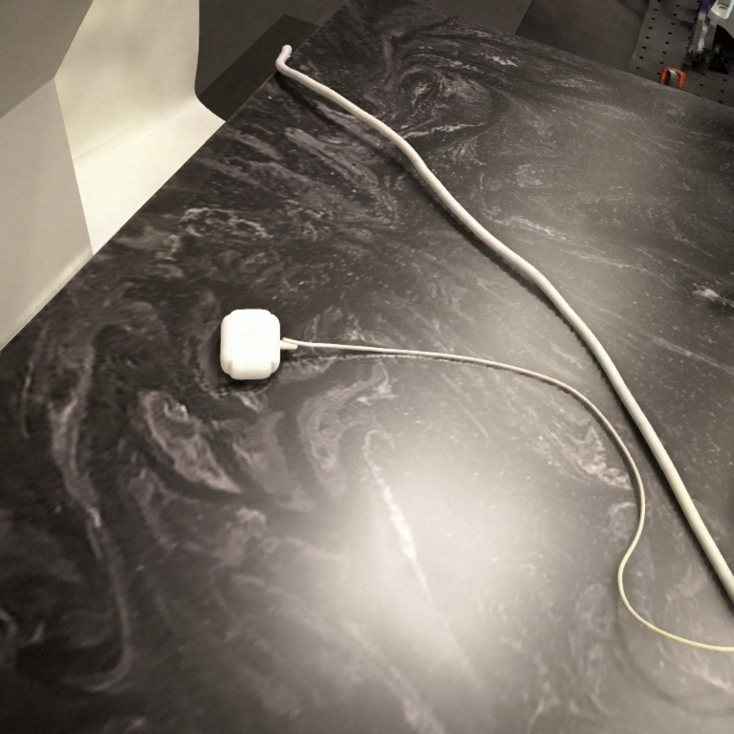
(1) How far off is pixel (561, 66) from whoever took this picture?
a: 37 inches
b: 78 inches
c: 347 inches
d: 164 inches
Solution: a
(2) Compared with the thick white power cable at (576, 323), is pixel (298, 598) farther from the camera?
a: No
b: Yes
Solution: a
(3) How far away does the white charger at (254, 334) sit from the point where this was shot?
a: 25 inches
b: 17 inches
c: 12 inches
d: 8 inches
Solution: a
